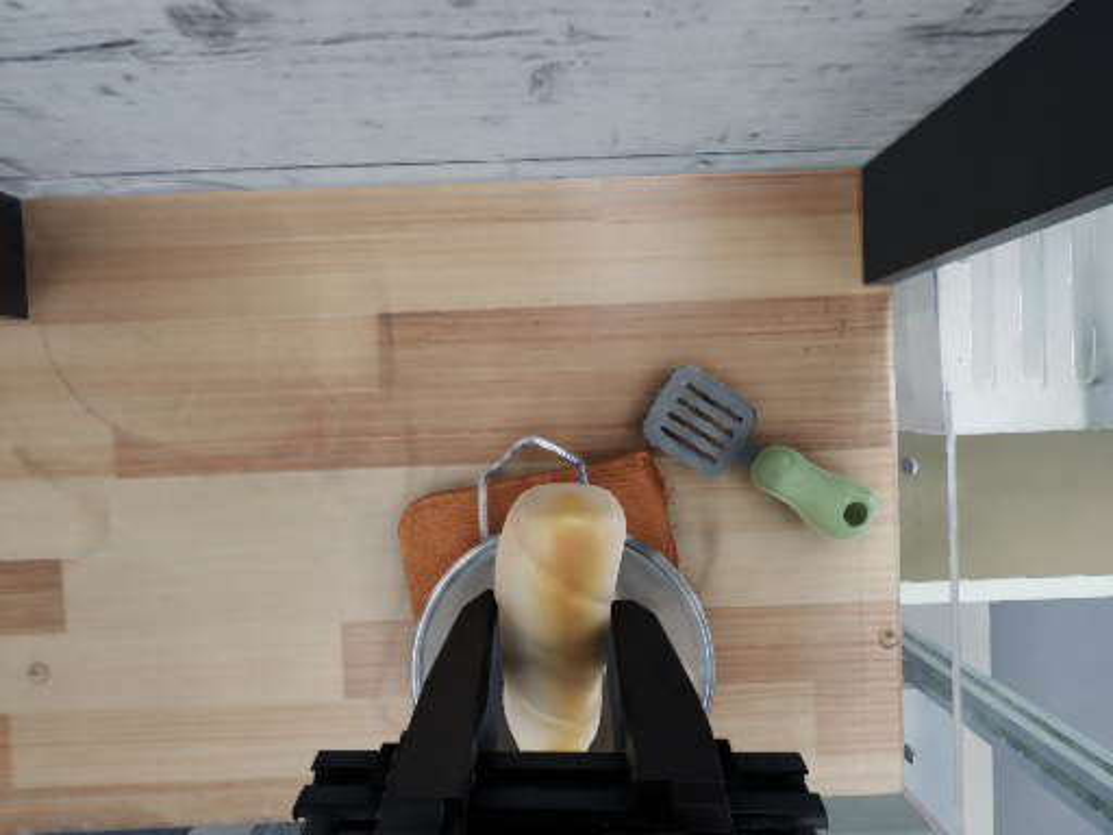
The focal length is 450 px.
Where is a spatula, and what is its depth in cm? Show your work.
Pixel: (827, 512)
Endpoints: (656, 394), (864, 529)
Size in pixels = sqrt((864 - 656)^2 + (529 - 394)^2) = 248 px
Real size ≈ 8.5 cm
Distance = focal length * real size / size in pixels = 450 * 8.5 / 248 = 15.4 cm
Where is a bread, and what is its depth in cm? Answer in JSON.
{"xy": [561, 655], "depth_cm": 11.3}
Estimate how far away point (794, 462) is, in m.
0.156
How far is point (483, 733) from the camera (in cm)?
9.3
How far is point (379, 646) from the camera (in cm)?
17.5
